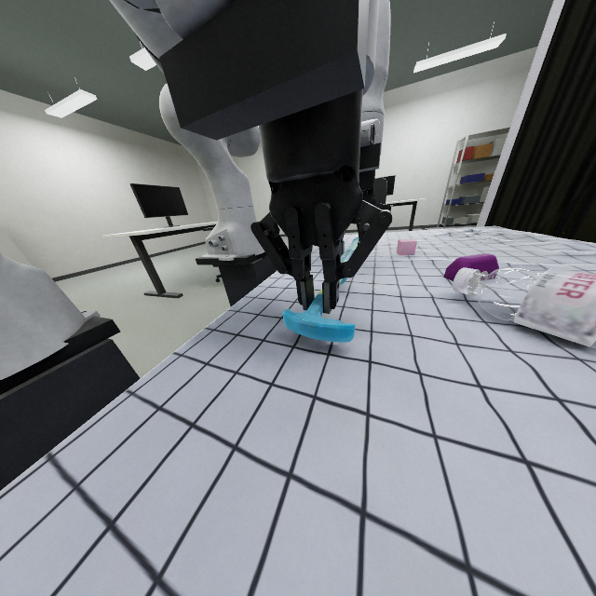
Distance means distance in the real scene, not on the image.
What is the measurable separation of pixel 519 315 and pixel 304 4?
0.885 feet

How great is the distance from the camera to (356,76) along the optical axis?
70 mm

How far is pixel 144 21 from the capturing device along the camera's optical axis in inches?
4.70

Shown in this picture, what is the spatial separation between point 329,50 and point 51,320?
1.144ft

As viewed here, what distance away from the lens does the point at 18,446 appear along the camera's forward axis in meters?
0.177

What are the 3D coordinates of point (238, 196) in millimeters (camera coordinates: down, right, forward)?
(-286, -167, 498)

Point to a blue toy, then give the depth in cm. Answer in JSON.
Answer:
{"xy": [339, 333], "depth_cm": 15.7}

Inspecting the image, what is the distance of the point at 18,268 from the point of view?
195mm

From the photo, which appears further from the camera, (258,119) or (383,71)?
(383,71)

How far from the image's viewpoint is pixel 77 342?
217mm

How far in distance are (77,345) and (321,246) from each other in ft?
1.038

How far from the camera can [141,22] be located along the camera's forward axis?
12.2cm

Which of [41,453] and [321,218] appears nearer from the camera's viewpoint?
[321,218]

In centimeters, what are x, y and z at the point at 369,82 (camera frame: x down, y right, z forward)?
(-14.3, 4.7, 11.7)

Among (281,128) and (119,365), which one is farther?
(119,365)

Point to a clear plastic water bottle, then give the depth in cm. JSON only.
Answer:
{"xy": [550, 311], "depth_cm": 15.5}

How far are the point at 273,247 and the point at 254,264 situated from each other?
15.22 inches

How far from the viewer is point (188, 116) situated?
89mm

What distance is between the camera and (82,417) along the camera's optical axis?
218 mm
